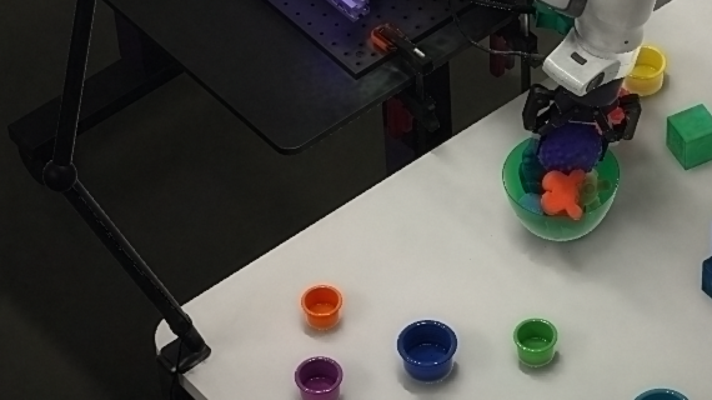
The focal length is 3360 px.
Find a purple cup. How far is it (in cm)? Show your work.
Pixel: (324, 386)
Edge pixels: (294, 378), (341, 378)
Apparent size = 341 - 294 = 47 px
True size ~ 5.8 cm
Distance from the camera = focal length * true size / apparent size = 3360 * 5.8 / 47 = 414.6 cm
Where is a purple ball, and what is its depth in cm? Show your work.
Pixel: (572, 145)
Edge pixels: (540, 145), (602, 152)
Apparent size = sqrt((602 - 540)**2 + (152 - 145)**2) = 62 px
True size ~ 7.8 cm
Distance from the camera = focal length * true size / apparent size = 3360 * 7.8 / 62 = 422.7 cm
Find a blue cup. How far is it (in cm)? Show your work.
Pixel: (431, 356)
Edge pixels: (427, 320), (427, 383)
Apparent size = 383 - 320 = 63 px
True size ~ 7.9 cm
Distance from the camera = focal length * true size / apparent size = 3360 * 7.9 / 63 = 421.3 cm
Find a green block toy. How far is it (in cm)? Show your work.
Pixel: (683, 139)
Edge pixels: (683, 110), (704, 163)
Apparent size = sqrt((704 - 683)**2 + (163 - 110)**2) = 57 px
True size ~ 7.5 cm
Distance from the camera = focal length * true size / apparent size = 3360 * 7.5 / 57 = 442.1 cm
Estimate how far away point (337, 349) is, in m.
4.21
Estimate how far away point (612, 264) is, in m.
4.29
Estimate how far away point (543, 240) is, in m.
4.33
